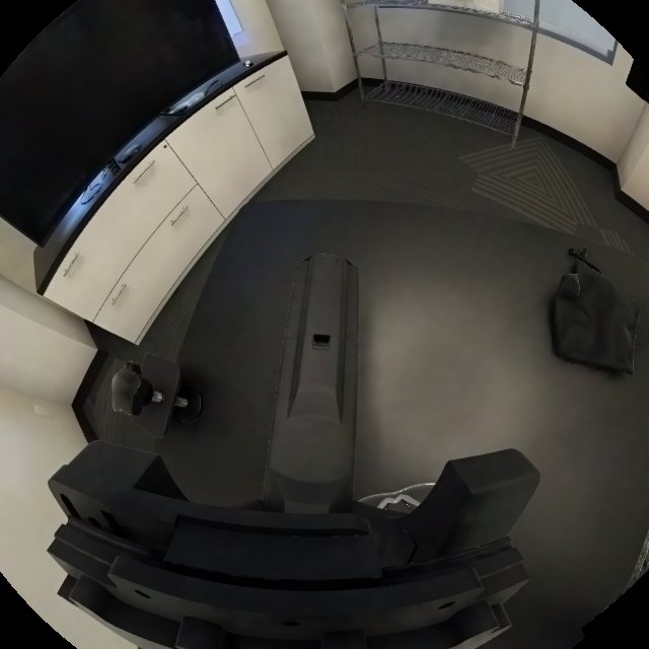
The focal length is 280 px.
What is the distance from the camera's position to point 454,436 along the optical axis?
206mm

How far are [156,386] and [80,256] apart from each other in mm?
1204

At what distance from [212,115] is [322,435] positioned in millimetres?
1565

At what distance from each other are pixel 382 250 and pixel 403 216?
0.176 ft

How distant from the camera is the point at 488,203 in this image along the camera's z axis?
48.70 inches

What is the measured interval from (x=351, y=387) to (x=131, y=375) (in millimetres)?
180

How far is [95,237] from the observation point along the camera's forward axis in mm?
934

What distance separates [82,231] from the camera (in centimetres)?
86.3

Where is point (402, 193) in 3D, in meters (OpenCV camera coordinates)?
(0.421, -0.713, 1.373)

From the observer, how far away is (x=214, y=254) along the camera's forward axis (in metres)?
1.52

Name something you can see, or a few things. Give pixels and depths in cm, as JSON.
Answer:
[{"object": "black drawstring bag", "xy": [582, 304], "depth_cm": 19.0}]

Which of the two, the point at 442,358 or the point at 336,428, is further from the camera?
the point at 442,358

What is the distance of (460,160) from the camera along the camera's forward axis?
138.5 centimetres

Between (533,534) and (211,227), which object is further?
(211,227)

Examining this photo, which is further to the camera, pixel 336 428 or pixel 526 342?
pixel 526 342

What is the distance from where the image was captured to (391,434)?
220 mm

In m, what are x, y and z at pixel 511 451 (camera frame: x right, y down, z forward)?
(0.041, 0.028, 0.047)

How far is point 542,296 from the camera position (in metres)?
0.22
